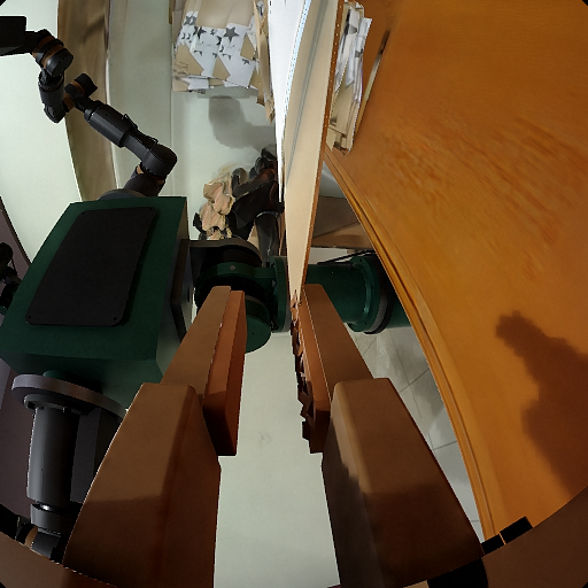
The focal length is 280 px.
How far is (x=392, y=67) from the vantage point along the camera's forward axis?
0.25 m

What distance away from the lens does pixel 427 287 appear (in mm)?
238

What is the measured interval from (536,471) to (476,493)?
0.224ft

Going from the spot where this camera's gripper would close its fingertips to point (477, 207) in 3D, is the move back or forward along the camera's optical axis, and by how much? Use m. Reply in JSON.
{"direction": "forward", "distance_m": 0.107}

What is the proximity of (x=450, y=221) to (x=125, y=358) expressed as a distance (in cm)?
33.1

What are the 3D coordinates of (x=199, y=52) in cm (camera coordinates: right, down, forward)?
(-31.5, -80.4, 66.4)

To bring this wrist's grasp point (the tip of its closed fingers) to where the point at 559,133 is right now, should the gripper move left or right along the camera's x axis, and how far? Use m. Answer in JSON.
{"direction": "right", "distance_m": 0.162}

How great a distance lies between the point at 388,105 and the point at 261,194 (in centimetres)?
78.6

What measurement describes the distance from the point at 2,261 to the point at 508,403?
712 millimetres

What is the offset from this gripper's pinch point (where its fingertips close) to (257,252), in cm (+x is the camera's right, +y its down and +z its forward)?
(-5.4, -7.4, 40.1)

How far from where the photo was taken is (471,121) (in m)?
0.16

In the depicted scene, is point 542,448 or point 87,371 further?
point 87,371

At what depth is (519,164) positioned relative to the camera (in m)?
0.13

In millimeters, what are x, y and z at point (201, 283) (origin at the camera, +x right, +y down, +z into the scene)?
(-133, -16, 394)

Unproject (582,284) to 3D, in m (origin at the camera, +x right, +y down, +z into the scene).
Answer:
(0.156, -0.005, 0.096)

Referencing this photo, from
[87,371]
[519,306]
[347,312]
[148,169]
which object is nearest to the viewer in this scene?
[519,306]

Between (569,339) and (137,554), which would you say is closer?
(137,554)

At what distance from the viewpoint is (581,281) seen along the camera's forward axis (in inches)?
3.80

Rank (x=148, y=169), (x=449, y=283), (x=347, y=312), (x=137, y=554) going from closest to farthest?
(x=137, y=554), (x=449, y=283), (x=347, y=312), (x=148, y=169)

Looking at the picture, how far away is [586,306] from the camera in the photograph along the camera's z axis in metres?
0.09

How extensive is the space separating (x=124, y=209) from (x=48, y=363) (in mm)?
276

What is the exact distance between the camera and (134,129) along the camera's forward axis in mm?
555

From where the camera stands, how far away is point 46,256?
0.31m

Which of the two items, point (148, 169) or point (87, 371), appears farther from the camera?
point (148, 169)

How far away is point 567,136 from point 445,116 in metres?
0.12

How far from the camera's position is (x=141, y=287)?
313mm

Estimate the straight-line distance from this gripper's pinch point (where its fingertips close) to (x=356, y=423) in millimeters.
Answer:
44
